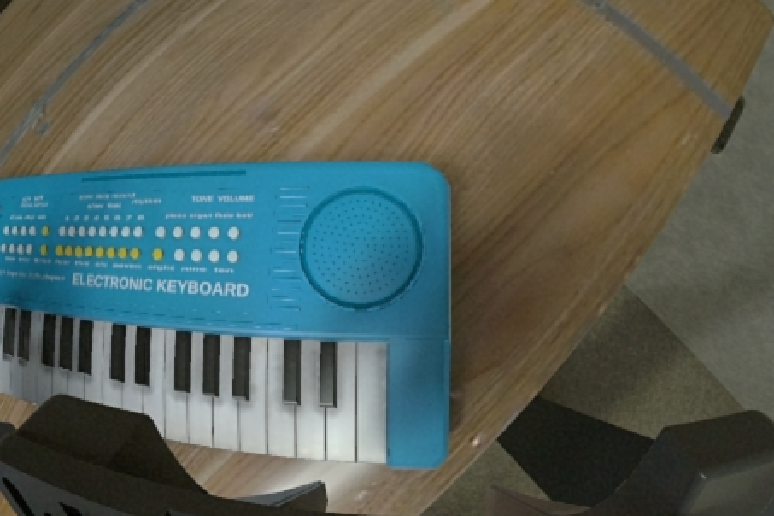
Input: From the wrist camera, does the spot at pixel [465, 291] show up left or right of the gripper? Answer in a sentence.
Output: The side of the gripper that the spot at pixel [465, 291] is on is the right.
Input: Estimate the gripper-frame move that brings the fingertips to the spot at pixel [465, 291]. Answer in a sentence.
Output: The TCP reaches the spot at pixel [465, 291] after a tool-frame translation of 34 mm to the right, 20 mm up and 136 mm forward.
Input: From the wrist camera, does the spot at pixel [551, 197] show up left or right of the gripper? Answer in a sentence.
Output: The side of the gripper that the spot at pixel [551, 197] is on is the right.
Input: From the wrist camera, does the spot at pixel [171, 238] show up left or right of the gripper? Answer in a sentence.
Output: The side of the gripper that the spot at pixel [171, 238] is on is the left.
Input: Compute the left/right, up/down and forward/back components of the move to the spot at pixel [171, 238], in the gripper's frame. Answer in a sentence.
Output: The hand-frame displacement from the fingertips to the spot at pixel [171, 238] is 135 mm to the left, 64 mm up and 107 mm forward.
